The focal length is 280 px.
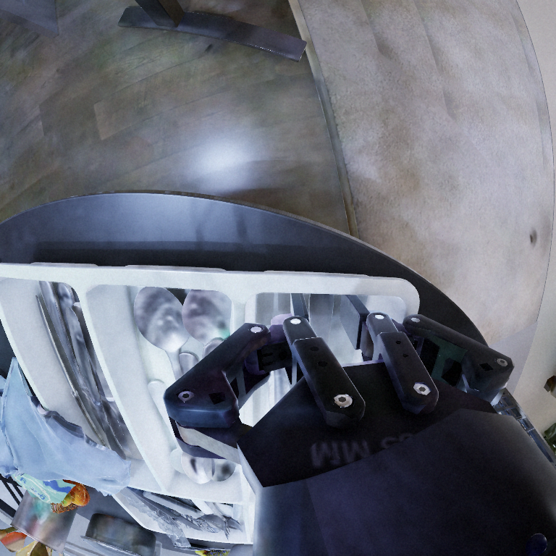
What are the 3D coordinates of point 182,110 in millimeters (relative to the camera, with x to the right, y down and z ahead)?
(-302, -533, 734)

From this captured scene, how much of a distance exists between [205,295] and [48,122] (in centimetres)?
114.9

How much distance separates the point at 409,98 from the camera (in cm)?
73.0

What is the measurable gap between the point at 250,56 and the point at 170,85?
271 mm

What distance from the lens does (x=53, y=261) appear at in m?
0.167

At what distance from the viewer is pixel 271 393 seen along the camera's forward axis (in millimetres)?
194

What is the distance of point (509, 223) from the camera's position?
91.1cm

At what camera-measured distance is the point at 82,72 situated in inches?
24.69

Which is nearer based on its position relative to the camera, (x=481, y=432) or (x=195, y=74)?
(x=481, y=432)

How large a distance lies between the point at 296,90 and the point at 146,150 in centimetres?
51.9

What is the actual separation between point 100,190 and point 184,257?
910mm

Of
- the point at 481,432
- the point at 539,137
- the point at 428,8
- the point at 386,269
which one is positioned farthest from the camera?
the point at 539,137

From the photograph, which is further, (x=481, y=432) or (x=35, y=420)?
(x=35, y=420)

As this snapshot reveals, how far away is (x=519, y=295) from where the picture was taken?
3.489 feet

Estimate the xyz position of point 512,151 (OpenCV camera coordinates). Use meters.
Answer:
(0.987, -0.533, 0.786)

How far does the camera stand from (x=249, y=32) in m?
0.623

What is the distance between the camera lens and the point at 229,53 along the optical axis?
66.5 cm

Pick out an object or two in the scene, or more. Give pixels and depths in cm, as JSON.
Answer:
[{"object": "blue towel", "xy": [26, 439], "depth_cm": 18.6}, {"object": "knife", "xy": [74, 335], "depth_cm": 17.2}]
